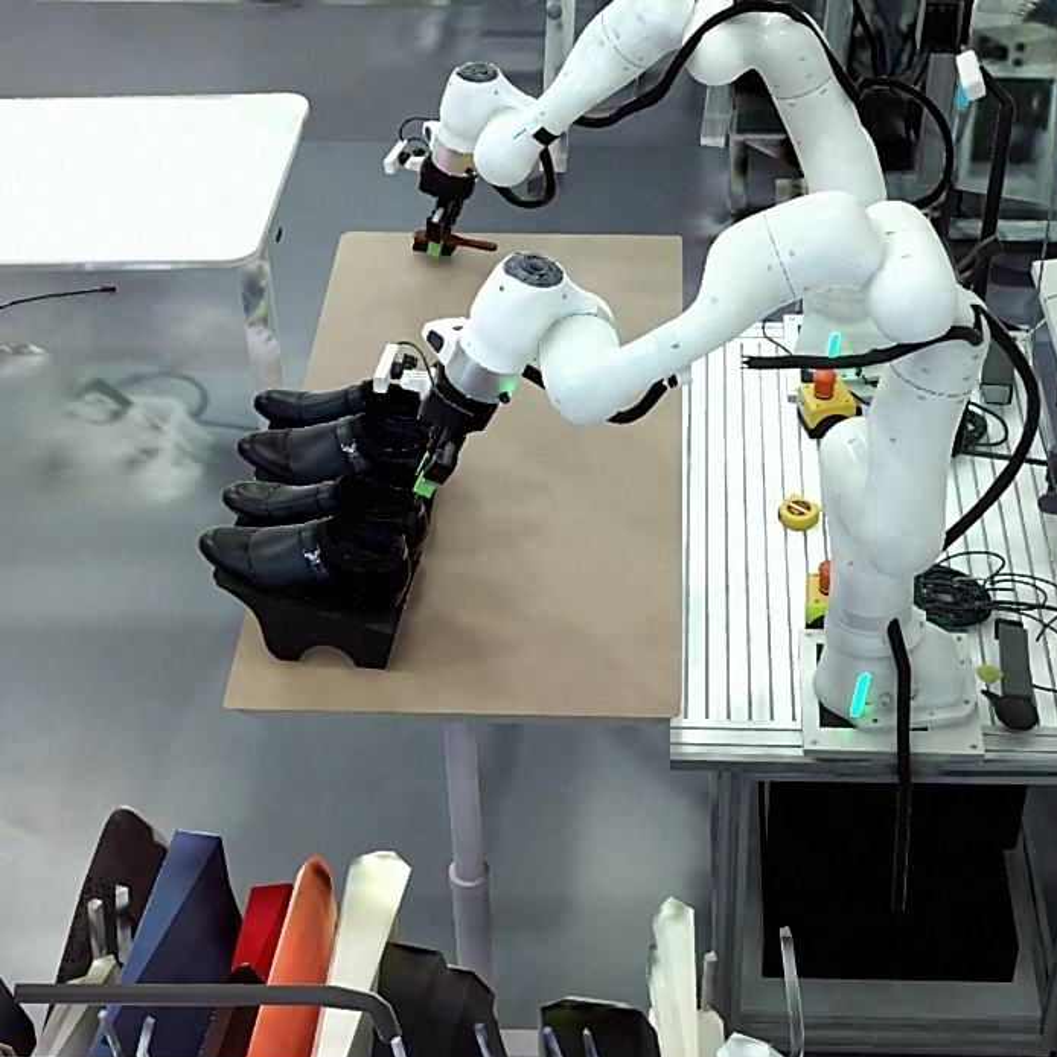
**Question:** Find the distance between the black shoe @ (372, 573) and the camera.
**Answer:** I'd estimate 8.5 feet.

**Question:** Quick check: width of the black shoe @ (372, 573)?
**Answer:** It measures about 0.3 feet.

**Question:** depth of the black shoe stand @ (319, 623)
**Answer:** Roughly 8.6 feet.

